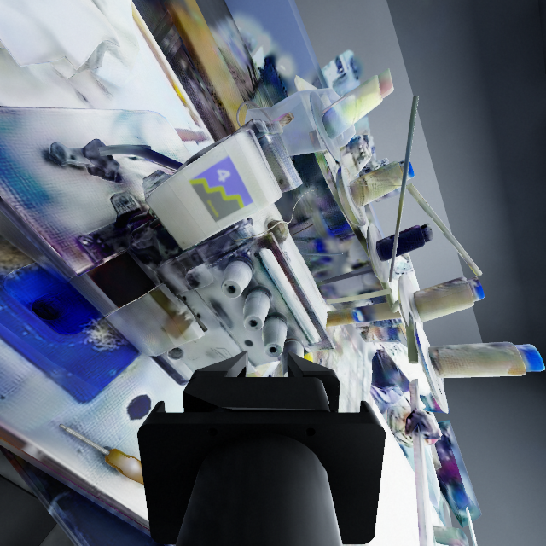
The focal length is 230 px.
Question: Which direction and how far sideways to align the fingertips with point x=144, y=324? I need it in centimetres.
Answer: left: 13.2

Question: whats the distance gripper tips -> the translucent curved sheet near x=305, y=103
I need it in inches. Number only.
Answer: 17.1

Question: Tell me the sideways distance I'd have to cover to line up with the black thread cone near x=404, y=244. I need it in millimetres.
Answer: right: 286

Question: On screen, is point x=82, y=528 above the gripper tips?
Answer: no

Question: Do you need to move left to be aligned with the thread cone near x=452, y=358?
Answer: no

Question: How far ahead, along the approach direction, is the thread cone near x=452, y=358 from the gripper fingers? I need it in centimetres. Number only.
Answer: 12.4

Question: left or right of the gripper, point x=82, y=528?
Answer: left

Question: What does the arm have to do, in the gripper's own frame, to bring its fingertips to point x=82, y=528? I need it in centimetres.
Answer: left: 21.1, down: 22.3, forward: 1.6

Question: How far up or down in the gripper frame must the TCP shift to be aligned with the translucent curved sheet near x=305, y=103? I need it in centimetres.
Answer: up: 33.2

